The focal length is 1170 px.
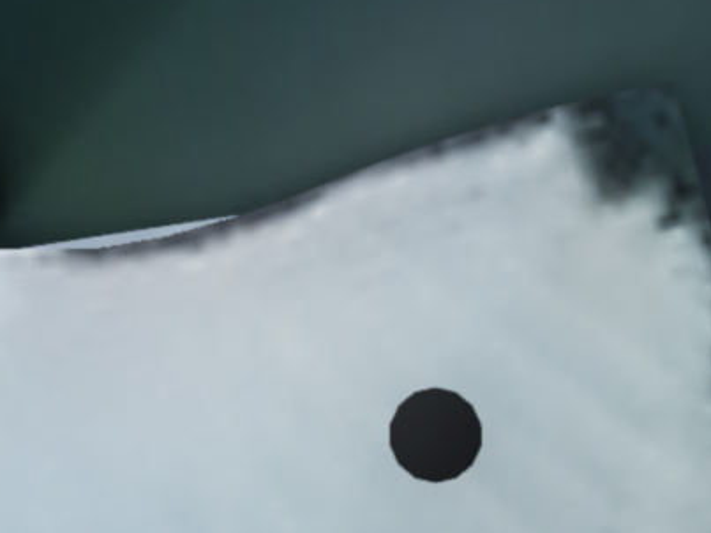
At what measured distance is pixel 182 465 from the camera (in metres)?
0.128

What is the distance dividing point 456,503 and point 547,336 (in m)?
0.021

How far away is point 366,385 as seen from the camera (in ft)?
0.423

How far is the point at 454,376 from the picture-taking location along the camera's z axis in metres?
0.129

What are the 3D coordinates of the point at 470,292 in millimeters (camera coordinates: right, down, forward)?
(13, 3, 130)

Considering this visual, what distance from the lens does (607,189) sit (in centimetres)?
13.1

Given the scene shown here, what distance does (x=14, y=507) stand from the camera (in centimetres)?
12.6

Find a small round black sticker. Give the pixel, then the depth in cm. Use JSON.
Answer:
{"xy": [445, 429], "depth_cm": 12.8}

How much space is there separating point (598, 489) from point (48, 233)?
0.067m

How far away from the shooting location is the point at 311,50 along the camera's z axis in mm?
135

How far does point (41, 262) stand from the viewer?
12.8 centimetres

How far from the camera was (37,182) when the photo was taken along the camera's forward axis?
0.436 ft

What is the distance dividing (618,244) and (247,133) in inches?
1.71

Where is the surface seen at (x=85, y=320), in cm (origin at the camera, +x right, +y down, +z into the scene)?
(-2.9, 0.6, 12.8)

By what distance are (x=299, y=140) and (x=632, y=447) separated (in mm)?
50
